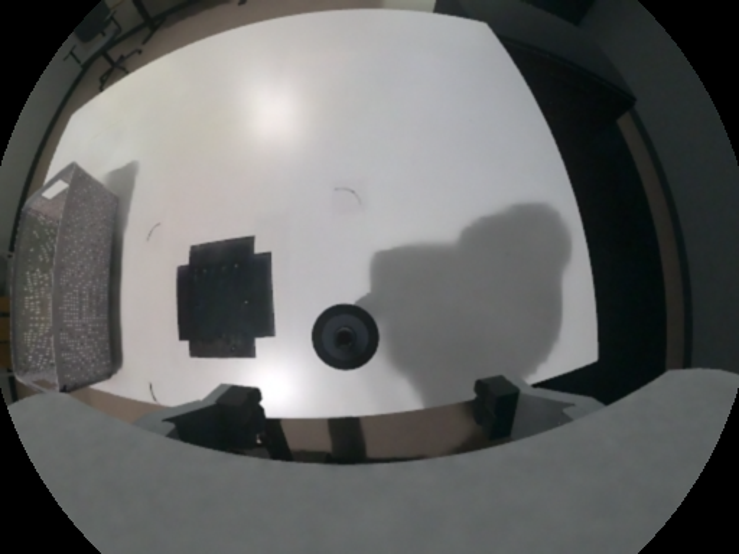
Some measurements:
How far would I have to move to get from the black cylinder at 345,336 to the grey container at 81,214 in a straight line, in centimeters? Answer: About 45.3 cm
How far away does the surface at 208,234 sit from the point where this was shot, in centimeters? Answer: About 30.9 cm
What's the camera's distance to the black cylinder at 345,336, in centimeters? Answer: About 12.6 cm
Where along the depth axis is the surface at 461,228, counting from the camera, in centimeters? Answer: About 32.2 cm
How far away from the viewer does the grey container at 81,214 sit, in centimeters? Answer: About 22.2 cm
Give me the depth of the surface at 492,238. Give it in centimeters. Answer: About 32.2 cm
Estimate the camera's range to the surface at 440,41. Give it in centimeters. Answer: About 38.4 cm
